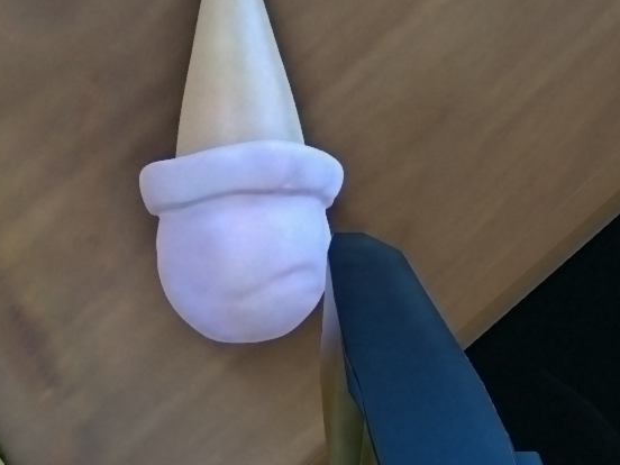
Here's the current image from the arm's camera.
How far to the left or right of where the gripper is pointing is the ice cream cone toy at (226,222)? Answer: The side offset from the fingertips to the ice cream cone toy at (226,222) works out to 0.011 m right.
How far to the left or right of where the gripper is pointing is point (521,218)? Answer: The side offset from the fingertips to point (521,218) works out to 0.080 m right.
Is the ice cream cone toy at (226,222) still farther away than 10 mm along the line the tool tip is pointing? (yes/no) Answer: yes
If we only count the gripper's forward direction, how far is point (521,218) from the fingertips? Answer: Looking down the gripper's axis, the fingertips are behind point (521,218) by 0.060 m.
